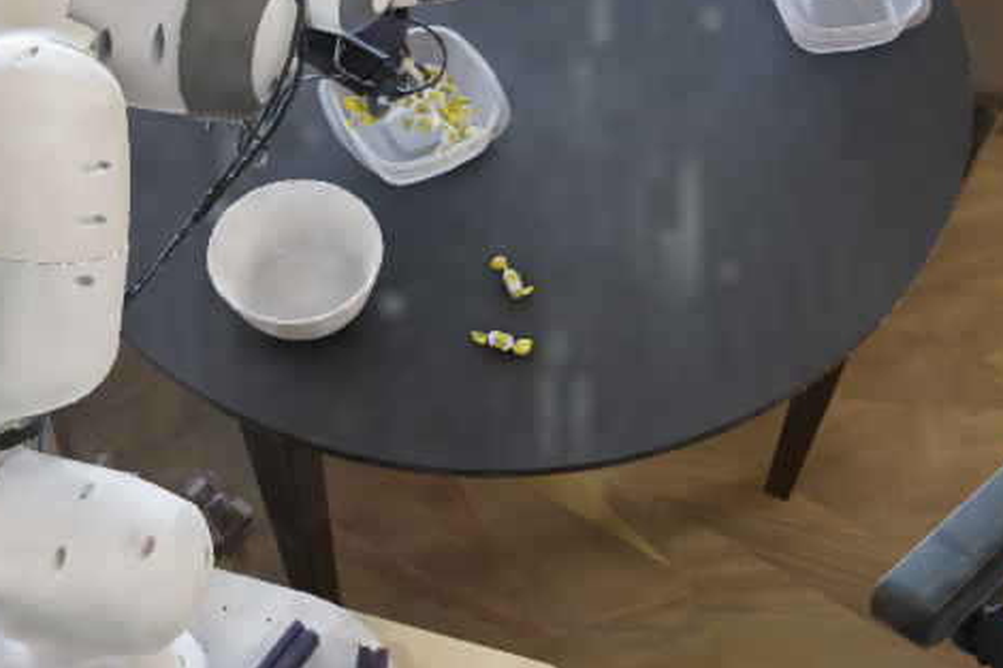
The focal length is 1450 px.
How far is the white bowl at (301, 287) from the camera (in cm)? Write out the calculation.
True size ≈ 16.1 cm
Edge pixels: (240, 198), (356, 314)
Size in the image = √((356 - 240)² + (314 - 198)²) = 164 px
Depth = focal length × true size / size in the image = 1450 × 16.1 / 164 = 142.3 cm
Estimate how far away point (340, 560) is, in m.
2.06
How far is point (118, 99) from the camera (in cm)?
79.2
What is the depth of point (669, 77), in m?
1.59
